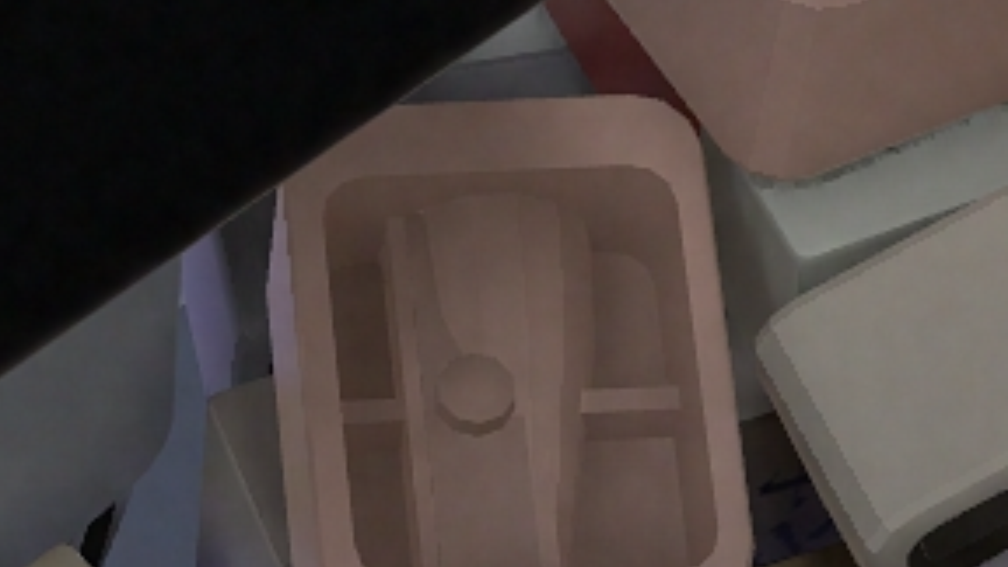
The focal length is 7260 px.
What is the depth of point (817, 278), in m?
0.348
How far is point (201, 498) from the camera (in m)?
0.366
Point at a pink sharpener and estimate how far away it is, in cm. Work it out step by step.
Position in the image: (582, 313)
Endpoints: (280, 439), (734, 397)
Size in pixels = √((734 − 280)² + (439 − 397)²) = 456 px
Physical size ≈ 2.2 cm
Depth = focal length × physical size ÷ size in pixels = 7260 × 2.2 ÷ 456 = 35.0 cm
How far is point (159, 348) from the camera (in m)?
0.356
